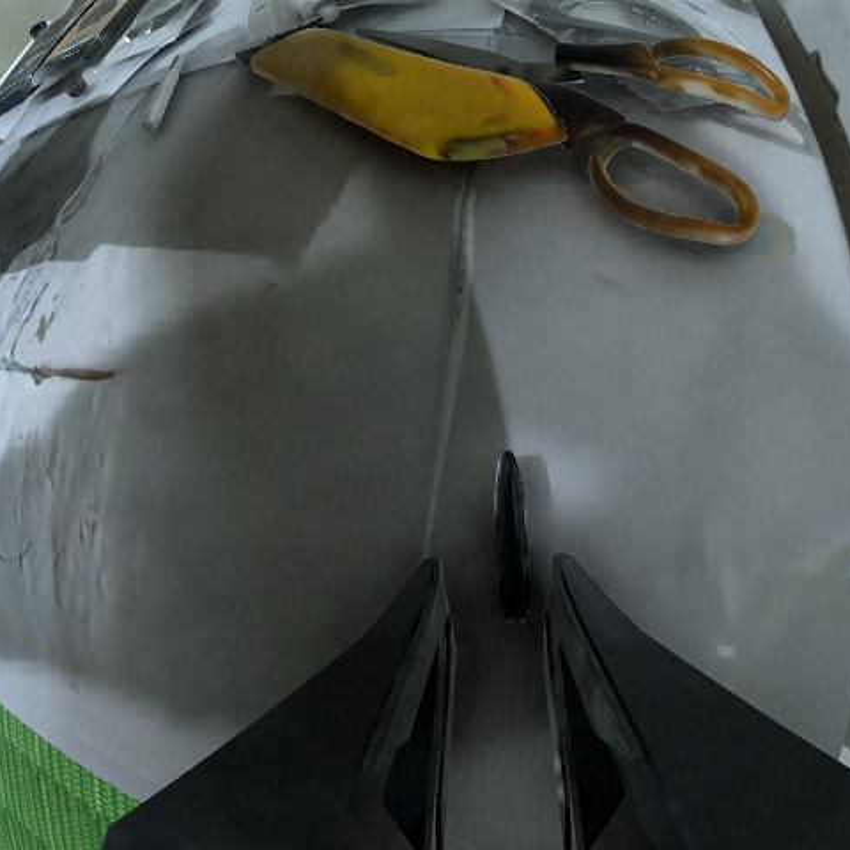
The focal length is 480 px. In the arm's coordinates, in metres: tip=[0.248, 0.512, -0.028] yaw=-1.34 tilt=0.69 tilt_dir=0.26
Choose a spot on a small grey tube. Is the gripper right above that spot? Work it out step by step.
Small grey tube: pixel (147, 124)
Going straight down, the gripper lands at: (495, 576)
Offset right in the picture ≈ -0.143 m
Offset up in the picture ≈ 0.177 m
Picture right, in the arm's axes = (cos(yaw), sin(yaw)) = (cos(-1.34), sin(-1.34)) = (0.229, -0.973)
Picture up, in the arm's axes = (-sin(yaw), cos(yaw)) = (0.973, 0.229)
Move = offset right × picture right + offset up × picture up = -0.143 × (0.229, -0.973) + 0.177 × (0.973, 0.229) = (0.139, 0.180) m
New position = tip + move = (0.248, 0.512) + (0.139, 0.180) = (0.387, 0.692) m
Length of the move = √(0.139² + 0.180²) = 0.227 m
Lined up (within 0.02 m)? 0.227 ≥ 0.02, so no
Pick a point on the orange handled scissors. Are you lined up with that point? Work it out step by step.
Orange handled scissors: pixel (602, 126)
Going straight down, the gripper lands at: (495, 576)
Offset right in the picture ≈ 0.038 m
Offset up in the picture ≈ 0.122 m
Picture right, in the arm's axes = (cos(yaw), sin(yaw)) = (cos(-1.34), sin(-1.34)) = (0.229, -0.973)
Picture up, in the arm's axes = (-sin(yaw), cos(yaw)) = (0.973, 0.229)
Move = offset right × picture right + offset up × picture up = 0.038 × (0.229, -0.973) + 0.122 × (0.973, 0.229) = (0.127, -0.009) m
New position = tip + move = (0.248, 0.512) + (0.127, -0.009) = (0.375, 0.503) m
Length of the move = √(0.127² + (-0.009)²) = 0.127 m
Lined up (within 0.02 m)? 0.127 ≥ 0.02, so no
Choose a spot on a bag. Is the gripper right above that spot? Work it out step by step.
Bag: pixel (142, 34)
Going straight down, the gripper lands at: (495, 576)
Offset right in the picture ≈ -0.204 m
Offset up in the picture ≈ 0.298 m
Picture right, in the arm's axes = (cos(yaw), sin(yaw)) = (cos(-1.34), sin(-1.34)) = (0.229, -0.973)
Picture up, in the arm's axes = (-sin(yaw), cos(yaw)) = (0.973, 0.229)
Move = offset right × picture right + offset up × picture up = -0.204 × (0.229, -0.973) + 0.298 × (0.973, 0.229) = (0.243, 0.267) m
New position = tip + move = (0.248, 0.512) + (0.243, 0.267) = (0.491, 0.779) m
Length of the move = √(0.243² + 0.267²) = 0.361 m
Lined up (within 0.02 m)? 0.361 ≥ 0.02, so no
